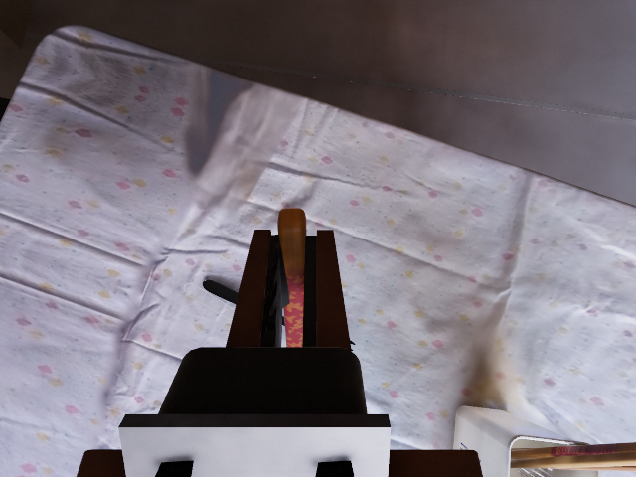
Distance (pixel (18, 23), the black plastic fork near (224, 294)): 125.3 centimeters.
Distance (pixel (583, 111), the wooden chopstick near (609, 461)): 125.2 centimeters.
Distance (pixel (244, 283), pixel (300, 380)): 6.1 centimeters.
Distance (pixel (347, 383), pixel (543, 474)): 46.6 centimeters.
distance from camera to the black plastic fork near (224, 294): 54.3 centimeters.
